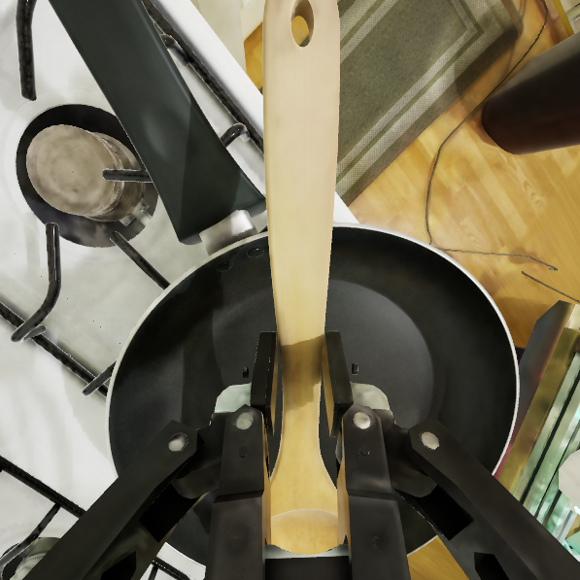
deeper of the stove grate at (54,287) and pixel (406,446) - the stove grate at (54,287)
estimated depth of pixel (395,112) - 106.0cm
the wooden spoon at (293,166) distance from lens - 9.8cm
sensor-to-pixel (19,155) distance - 26.6cm
Distance (the stove grate at (54,287), the wooden spoon at (293,166)) - 18.2cm
depth of pixel (187,394) - 20.9cm
dist pixel (374,202) to pixel (187,394) - 109.3cm
pixel (306,204) vs pixel (374,202) nearer - pixel (306,204)
